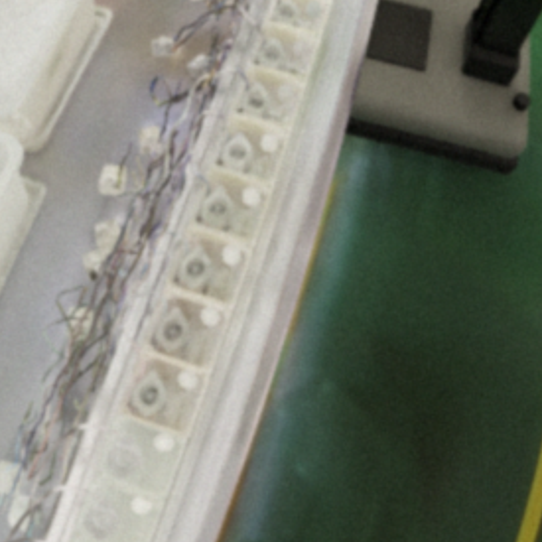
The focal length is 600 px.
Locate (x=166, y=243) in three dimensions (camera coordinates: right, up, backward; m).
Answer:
(-0.082, 0.021, -0.464)

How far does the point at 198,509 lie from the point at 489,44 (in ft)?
4.037

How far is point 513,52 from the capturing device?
1.264 meters

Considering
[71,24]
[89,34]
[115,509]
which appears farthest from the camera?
[89,34]

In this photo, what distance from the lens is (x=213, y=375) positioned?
1.439 ft

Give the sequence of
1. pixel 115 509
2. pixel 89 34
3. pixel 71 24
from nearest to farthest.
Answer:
pixel 115 509
pixel 71 24
pixel 89 34

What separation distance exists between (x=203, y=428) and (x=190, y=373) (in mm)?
42

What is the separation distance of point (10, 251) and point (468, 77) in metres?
1.166

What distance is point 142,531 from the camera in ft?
1.341

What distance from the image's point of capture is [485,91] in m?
1.352

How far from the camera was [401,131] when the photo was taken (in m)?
1.412

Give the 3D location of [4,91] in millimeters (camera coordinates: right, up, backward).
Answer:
(-279, 183, -564)

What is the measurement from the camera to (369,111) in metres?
1.353

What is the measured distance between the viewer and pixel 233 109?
1.560 ft

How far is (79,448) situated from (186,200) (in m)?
0.215

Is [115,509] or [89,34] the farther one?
[89,34]

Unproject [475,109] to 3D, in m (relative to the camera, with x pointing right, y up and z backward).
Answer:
(0.494, 0.371, -1.338)

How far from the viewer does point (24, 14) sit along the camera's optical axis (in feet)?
1.920

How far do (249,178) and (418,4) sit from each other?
3.958ft

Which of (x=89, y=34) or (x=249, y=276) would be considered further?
(x=89, y=34)

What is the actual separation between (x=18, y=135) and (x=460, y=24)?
1.204m

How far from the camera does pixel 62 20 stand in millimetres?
561
